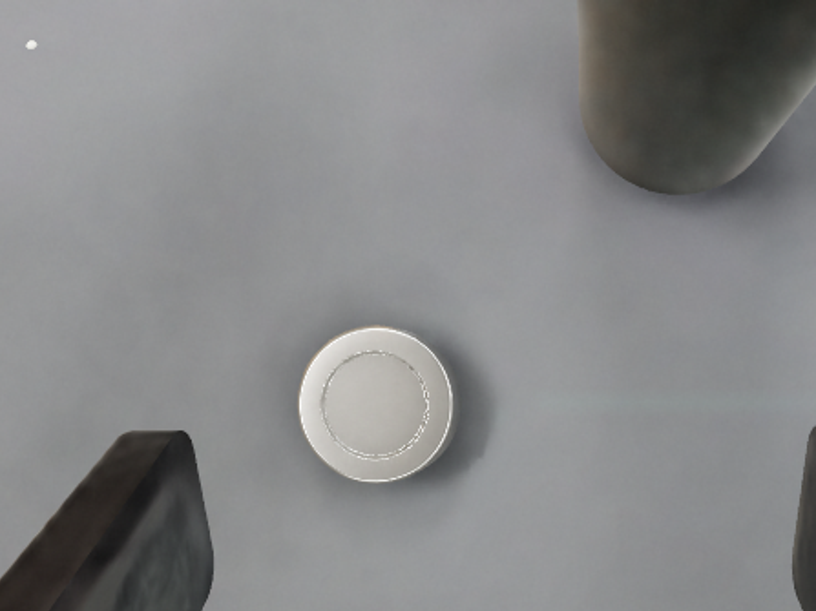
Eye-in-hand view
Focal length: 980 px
The lateral correction needed for point <28, 161> is to the left.
The left/right displacement of point <104, 380> relative to the tool tip is 15.8 centimetres to the left.
Along the tool axis, point <28, 161> sits beyond the tool tip by 26.9 centimetres.
